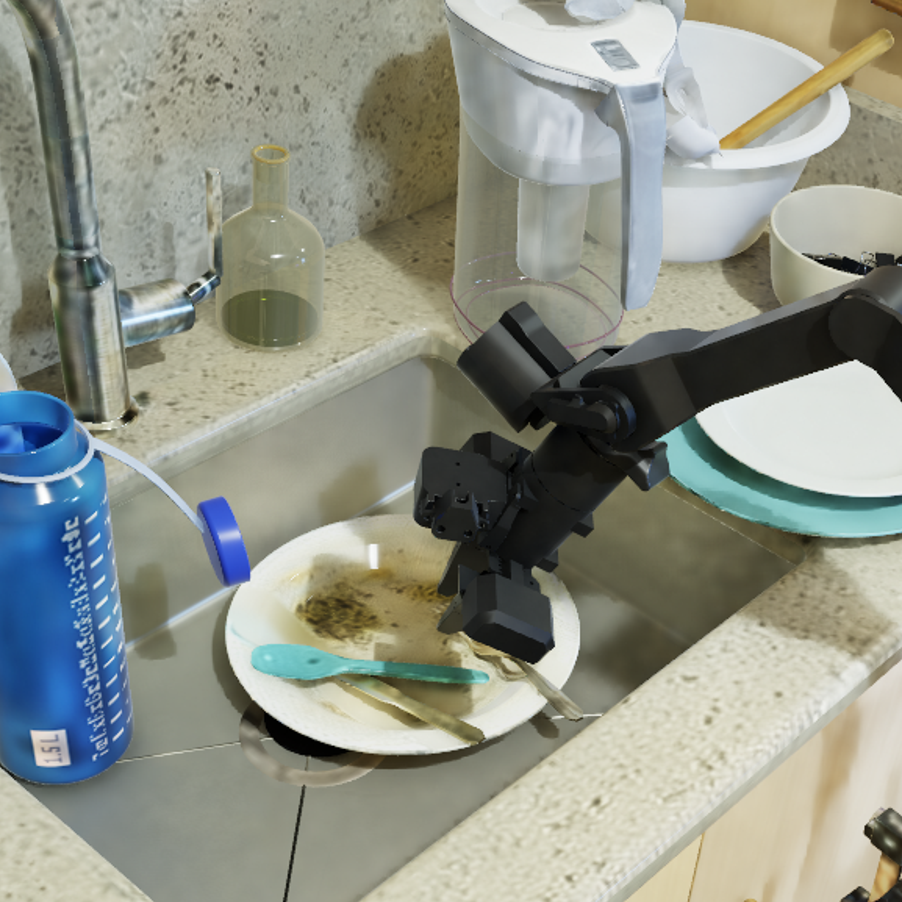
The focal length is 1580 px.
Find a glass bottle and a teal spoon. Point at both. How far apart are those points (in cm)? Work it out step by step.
Glass bottle: pixel (285, 263), depth ~ 118.0 cm
Teal spoon: pixel (274, 663), depth ~ 117.2 cm
Difference in the image plane ~ 29.8 cm
Depth difference = 118.0 - 117.2 = 0.8 cm
Total distance = sqrt(difference in the image plane**2 + depth difference**2) = sqrt(29.8**2 + 0.8**2) = 29.8 cm
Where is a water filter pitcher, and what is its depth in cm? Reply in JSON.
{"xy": [522, 149], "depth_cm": 112.3}
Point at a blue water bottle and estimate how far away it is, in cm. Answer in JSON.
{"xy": [35, 505], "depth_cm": 94.0}
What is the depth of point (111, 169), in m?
1.140
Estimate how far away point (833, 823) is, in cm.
125.8
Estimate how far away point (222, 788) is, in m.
1.115
